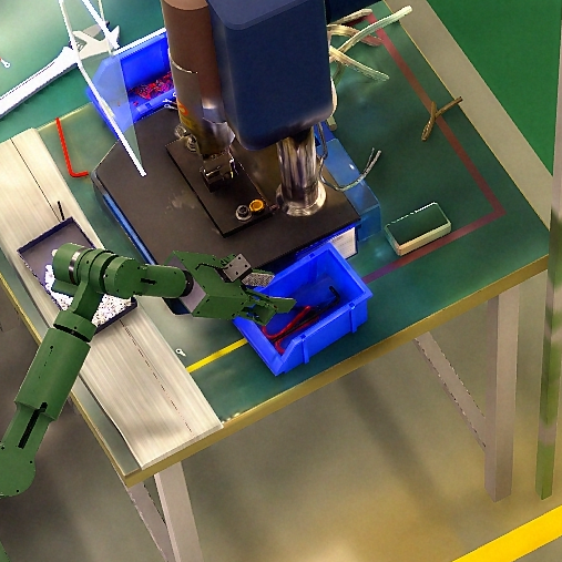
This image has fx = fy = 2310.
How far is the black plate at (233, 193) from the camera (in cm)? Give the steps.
Real size ≈ 8.6 cm
Edge pixels: (195, 196), (241, 166)
Size in the image = √((241 − 195)² + (196 − 166)²) = 55 px
Distance from the camera = focal length × real size / size in the image = 2310 × 8.6 / 55 = 361.2 cm
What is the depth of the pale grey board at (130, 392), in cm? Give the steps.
Real size ≈ 14.1 cm
Edge pixels: (102, 412), (180, 360)
Size in the image = √((180 − 102)² + (412 − 360)²) = 94 px
Distance from the camera = focal length × real size / size in the image = 2310 × 14.1 / 94 = 346.5 cm
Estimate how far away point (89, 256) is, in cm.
309.4
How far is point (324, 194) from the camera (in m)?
3.522
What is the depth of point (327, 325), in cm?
341.6
